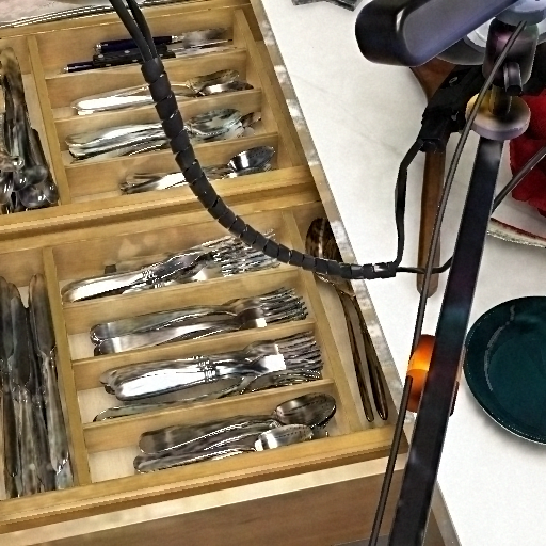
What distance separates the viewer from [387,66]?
117.3 centimetres

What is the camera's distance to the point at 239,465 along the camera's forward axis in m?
1.06

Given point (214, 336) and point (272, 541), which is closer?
point (272, 541)

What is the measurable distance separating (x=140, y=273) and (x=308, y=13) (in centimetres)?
29.3

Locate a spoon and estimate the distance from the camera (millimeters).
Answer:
(299, 434), 1105 millimeters

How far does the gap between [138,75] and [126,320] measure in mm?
327

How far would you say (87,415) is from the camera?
3.802 feet

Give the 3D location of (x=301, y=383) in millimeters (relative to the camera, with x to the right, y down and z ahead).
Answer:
(25, 96, 1130)

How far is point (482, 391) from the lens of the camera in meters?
0.92

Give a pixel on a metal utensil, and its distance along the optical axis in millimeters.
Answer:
(23,143), 1297 millimeters

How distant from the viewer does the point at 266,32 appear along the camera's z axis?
1230 millimetres

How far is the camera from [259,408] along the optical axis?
1.14 meters

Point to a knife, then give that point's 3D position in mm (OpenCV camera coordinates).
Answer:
[10,414], at (-228, 123, 1124)

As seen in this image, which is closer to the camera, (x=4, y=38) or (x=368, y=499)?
(x=368, y=499)

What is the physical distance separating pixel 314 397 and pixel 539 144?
29.1cm

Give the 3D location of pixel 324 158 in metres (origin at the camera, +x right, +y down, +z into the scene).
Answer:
(0.044, -0.097, 1.096)

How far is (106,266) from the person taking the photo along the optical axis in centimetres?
125.3

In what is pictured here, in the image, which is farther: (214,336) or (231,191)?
(231,191)

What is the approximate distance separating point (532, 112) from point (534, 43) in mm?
450

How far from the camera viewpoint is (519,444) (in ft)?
3.01
